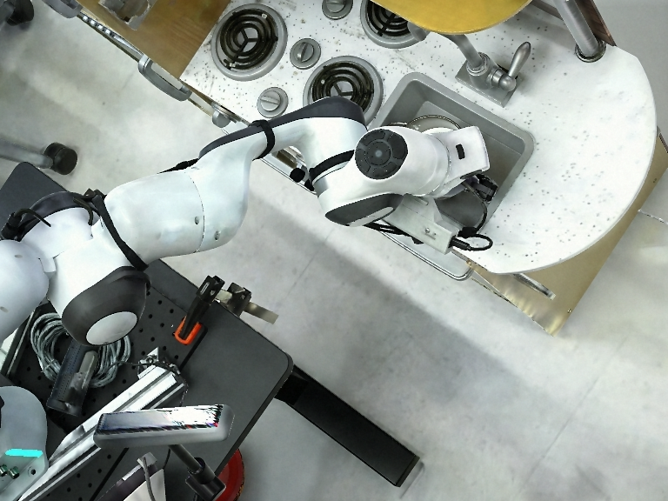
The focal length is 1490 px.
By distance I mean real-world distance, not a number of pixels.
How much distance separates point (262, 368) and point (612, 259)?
0.859m

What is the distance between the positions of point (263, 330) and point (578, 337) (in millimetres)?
632

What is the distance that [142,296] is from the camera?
1875 mm

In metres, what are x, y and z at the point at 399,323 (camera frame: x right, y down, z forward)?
(0.126, 0.139, 2.855)

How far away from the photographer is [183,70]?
2.495m

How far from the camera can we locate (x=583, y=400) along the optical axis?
2689 mm

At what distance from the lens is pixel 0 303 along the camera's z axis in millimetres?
1822

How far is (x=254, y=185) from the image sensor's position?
119.92 inches

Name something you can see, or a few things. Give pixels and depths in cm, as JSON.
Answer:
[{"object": "grey cable", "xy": [37, 344], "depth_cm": 225.4}, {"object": "tap spout", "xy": [459, 38], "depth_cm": 213.7}, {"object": "tap lever", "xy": [507, 83], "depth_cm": 222.0}]

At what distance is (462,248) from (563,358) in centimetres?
69.4

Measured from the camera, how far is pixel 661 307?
268.0 centimetres

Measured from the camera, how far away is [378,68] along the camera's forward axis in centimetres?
236.4

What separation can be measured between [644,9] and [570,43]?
640mm

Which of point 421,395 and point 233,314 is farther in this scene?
point 421,395

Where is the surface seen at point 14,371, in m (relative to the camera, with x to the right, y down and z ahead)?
(-0.489, 0.186, 2.284)

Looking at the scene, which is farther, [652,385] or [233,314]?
[652,385]

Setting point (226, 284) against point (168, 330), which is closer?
point (168, 330)

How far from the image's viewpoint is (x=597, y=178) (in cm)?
218.7
